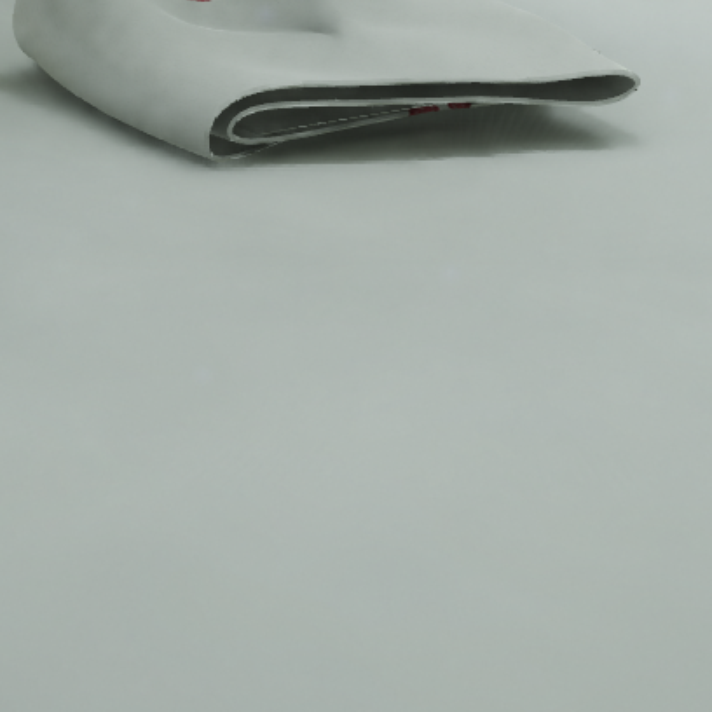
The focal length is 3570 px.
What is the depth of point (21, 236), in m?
1.024
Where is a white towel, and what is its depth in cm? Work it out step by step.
Position in the image: (342, 58)
Edges: (26, 54), (582, 43)
Size in the image = √((582 − 26)² + (54 − 43)²) = 556 px
True size ≈ 19.1 cm
Distance = focal length × true size ÷ size in the image = 3570 × 19.1 ÷ 556 = 122.6 cm
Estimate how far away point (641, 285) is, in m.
0.988
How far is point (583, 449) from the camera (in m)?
0.840
